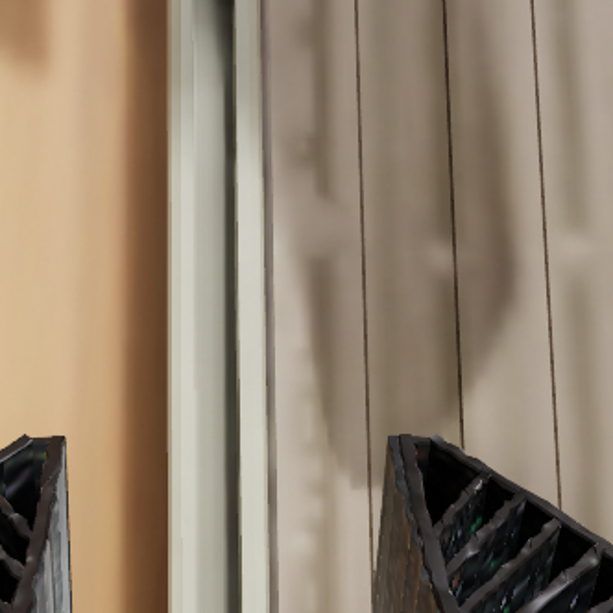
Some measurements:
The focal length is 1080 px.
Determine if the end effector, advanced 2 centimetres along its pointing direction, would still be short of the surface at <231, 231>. Yes
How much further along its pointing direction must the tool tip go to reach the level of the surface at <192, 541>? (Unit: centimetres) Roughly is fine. Around 1 centimetre to go.
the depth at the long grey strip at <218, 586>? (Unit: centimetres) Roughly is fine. 13 centimetres or so.
